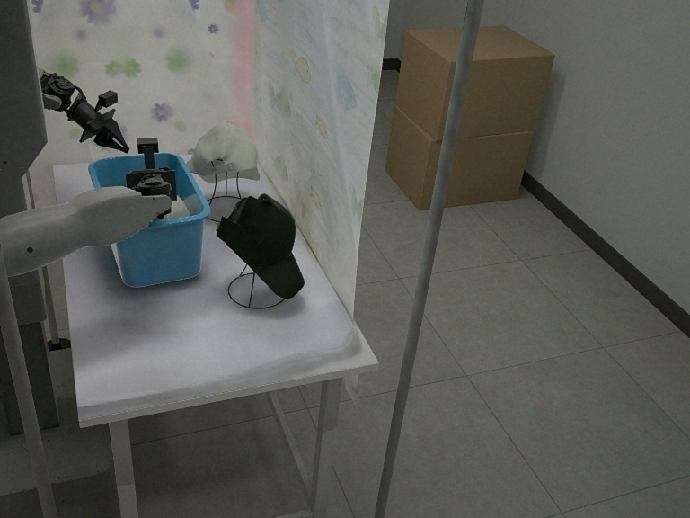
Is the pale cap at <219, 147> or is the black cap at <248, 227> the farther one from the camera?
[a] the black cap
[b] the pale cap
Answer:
b
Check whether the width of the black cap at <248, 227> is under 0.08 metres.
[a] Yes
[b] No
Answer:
b
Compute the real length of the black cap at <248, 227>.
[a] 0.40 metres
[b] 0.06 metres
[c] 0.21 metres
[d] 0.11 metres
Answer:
c
